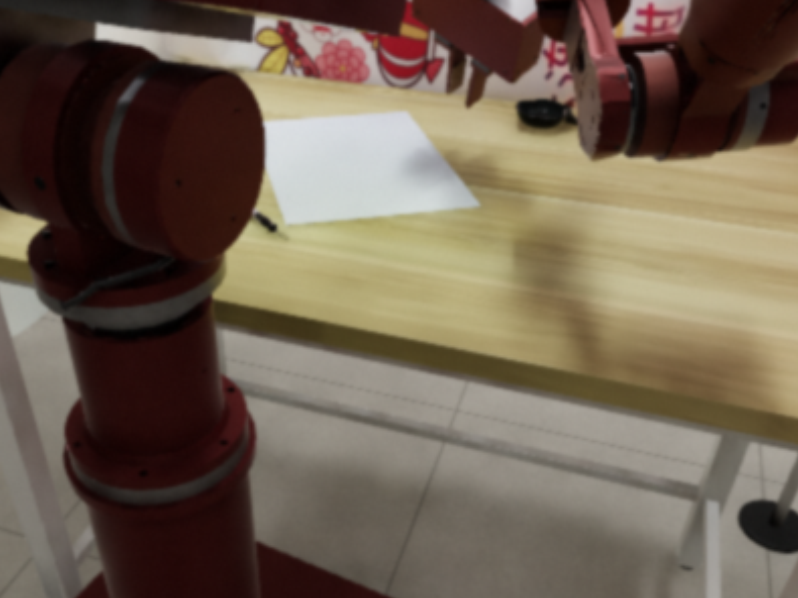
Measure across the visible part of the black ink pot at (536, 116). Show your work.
Actual span ≈ 7.0 cm
Opposite edges: (517, 114), (573, 114)
Span in the image = 573 − 517 = 56 px
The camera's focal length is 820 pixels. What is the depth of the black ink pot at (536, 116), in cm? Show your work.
Depth = focal length × actual span / span in the image = 820 × 7.0 / 56 = 102.5 cm
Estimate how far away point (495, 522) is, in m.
1.493
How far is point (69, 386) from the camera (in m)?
1.810
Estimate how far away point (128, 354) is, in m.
0.524
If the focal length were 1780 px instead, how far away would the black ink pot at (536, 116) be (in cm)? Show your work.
Depth = focal length × actual span / span in the image = 1780 × 7.0 / 56 = 222.5 cm
